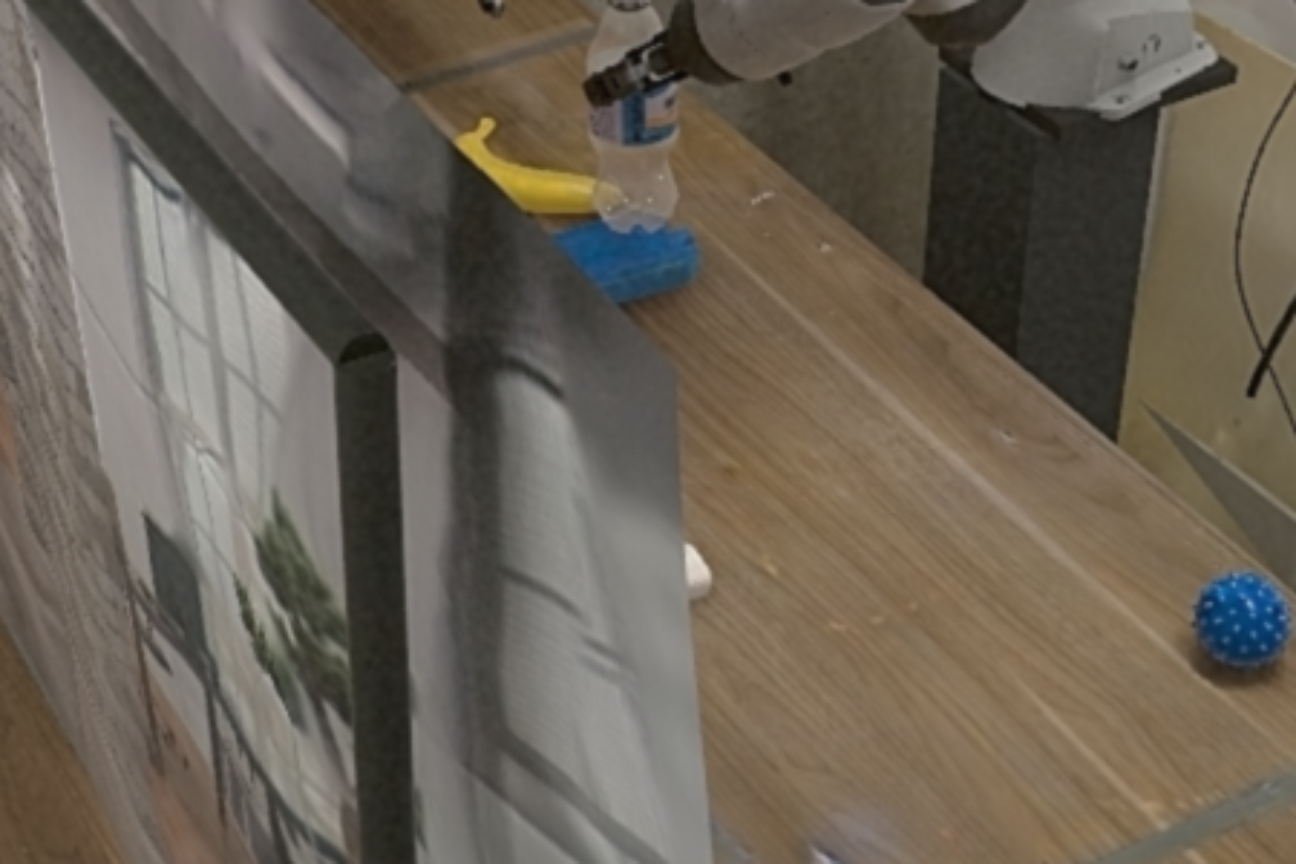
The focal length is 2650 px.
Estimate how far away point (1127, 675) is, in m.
1.734
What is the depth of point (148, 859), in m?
1.562
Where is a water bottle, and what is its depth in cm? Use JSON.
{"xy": [623, 162], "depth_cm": 203.6}
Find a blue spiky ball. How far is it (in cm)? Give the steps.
Pixel: (1251, 606)
Opposite edges: (1201, 599), (1284, 640)
Span in pixels = √((1284 − 1201)² + (640 − 599)²) = 93 px
Actual span ≈ 5.7 cm
Depth = focal length × actual span ÷ span in pixels = 2650 × 5.7 ÷ 93 = 162.4 cm
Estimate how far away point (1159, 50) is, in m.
2.363
